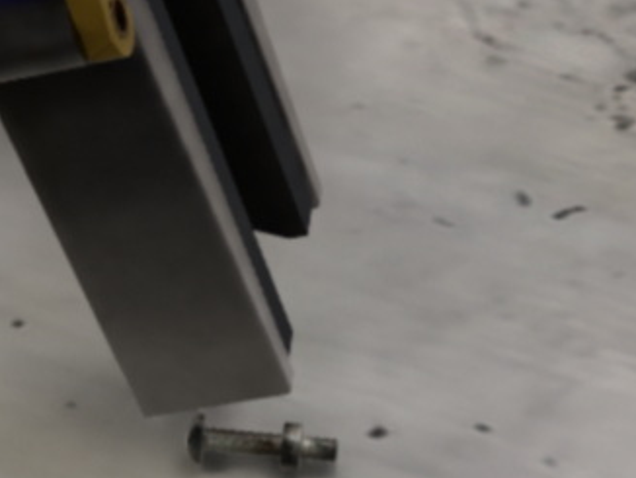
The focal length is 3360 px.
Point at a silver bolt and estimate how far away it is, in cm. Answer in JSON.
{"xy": [242, 439], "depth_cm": 49.0}
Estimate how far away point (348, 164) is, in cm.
54.8
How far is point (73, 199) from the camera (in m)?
0.434
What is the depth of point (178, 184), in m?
0.431
